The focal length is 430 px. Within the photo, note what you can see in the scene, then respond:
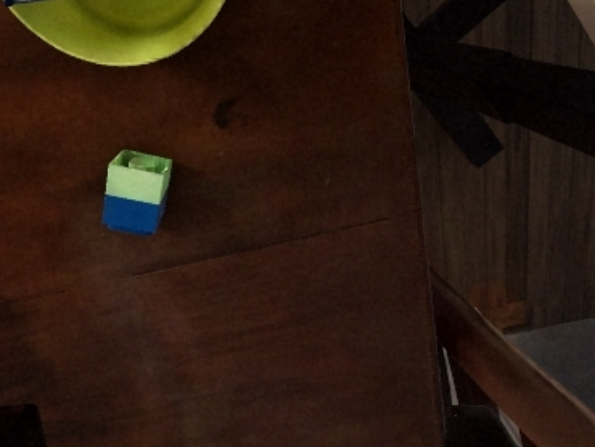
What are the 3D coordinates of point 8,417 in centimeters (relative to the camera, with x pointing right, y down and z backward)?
(-4.8, 3.1, -6.9)

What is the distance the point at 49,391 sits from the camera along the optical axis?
343mm

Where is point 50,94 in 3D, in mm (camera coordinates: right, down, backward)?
(-152, -80, -244)

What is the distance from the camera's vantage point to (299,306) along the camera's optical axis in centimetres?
33.3

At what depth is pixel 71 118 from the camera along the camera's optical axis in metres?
0.251

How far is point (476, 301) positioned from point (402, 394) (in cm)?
104.0

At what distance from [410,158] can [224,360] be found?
212 mm

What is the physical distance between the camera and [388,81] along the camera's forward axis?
265 millimetres

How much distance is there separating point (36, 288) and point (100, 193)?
9.3cm

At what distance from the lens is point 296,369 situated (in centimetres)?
36.0

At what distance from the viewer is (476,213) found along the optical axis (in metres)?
1.194

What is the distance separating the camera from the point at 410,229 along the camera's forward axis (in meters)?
0.314

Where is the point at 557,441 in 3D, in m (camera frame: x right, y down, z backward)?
(0.164, 0.137, -0.303)

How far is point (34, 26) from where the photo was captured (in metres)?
0.187

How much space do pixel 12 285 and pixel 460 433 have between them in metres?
0.322

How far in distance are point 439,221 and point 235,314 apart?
0.965 meters

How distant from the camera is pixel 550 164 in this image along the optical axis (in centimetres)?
115.4
